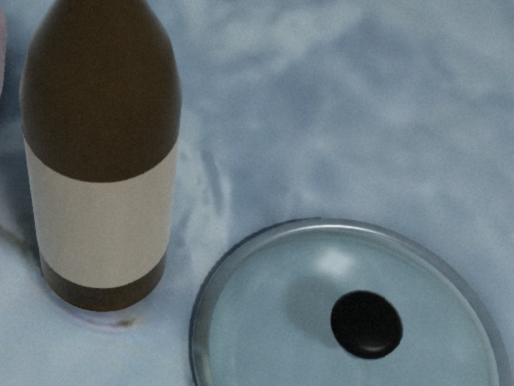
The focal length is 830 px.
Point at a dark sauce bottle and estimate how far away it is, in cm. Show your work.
Position in the image: (121, 134)
Opposite edges: (22, 76), (183, 89)
Size in pixels = √((183 - 22)² + (89 - 76)²) = 162 px
Actual size ≈ 6.7 cm
Distance = focal length · actual size / size in pixels = 830 · 6.7 / 162 = 34.3 cm
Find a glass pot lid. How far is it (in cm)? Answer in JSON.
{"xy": [353, 326], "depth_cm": 39.9}
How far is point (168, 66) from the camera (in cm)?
33.4
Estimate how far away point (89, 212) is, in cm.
36.8
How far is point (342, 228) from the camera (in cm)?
48.1
